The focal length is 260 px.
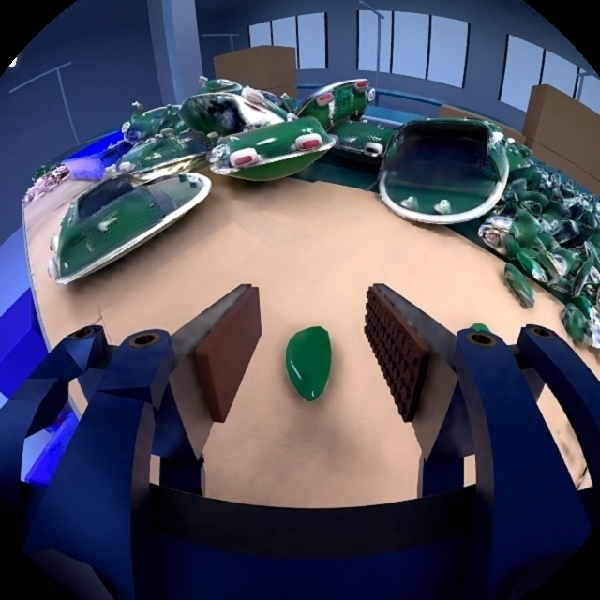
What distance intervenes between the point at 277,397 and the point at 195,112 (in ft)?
0.99

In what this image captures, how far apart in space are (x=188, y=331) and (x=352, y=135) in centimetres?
32.8

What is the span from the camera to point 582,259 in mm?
138

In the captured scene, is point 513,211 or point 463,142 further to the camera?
point 463,142

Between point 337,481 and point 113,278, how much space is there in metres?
0.22

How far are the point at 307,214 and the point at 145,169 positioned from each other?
0.19 metres

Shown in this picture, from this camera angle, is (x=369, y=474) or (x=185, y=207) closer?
(x=369, y=474)

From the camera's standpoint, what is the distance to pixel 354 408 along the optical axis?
11.2cm

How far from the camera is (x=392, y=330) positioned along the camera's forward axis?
2.52 inches

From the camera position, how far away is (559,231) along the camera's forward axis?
0.15 metres

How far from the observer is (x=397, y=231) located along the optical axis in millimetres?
202

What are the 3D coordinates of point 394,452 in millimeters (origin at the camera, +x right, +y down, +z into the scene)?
(42, 68, 96)

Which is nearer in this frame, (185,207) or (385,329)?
(385,329)

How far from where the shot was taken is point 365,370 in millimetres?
125

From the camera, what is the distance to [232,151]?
0.675 ft

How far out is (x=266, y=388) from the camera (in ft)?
0.39

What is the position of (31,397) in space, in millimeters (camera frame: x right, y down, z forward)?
(-37, 14, 20)

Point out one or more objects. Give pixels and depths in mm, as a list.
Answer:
- green housing (418, 159): 238 mm
